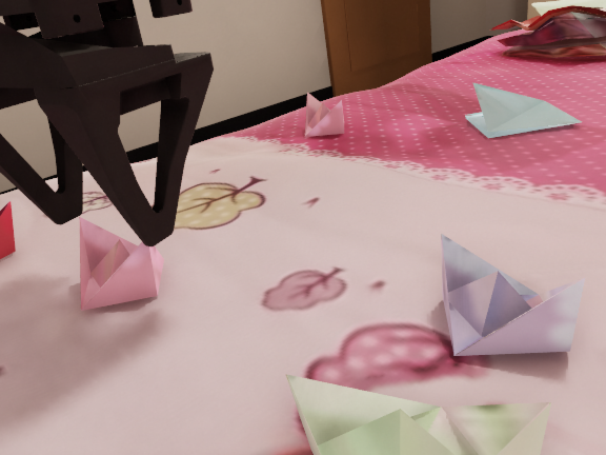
Q1. Need the farther of the lavender paper boat at (490, 328) and the pink paper boat at (103, 277) from the camera.
Options: the lavender paper boat | the pink paper boat
A1. the pink paper boat

Q2. The light blue folded paper at (519, 115) is how far from the camera?
Options: 16.9 inches | 6.7 inches | 10.6 inches
A2. 16.9 inches

Q3. I'd like to know which is nearer the camera: the surface at (562, 48) or the surface at (130, 300).
Options: the surface at (562, 48) | the surface at (130, 300)
A3. the surface at (130, 300)

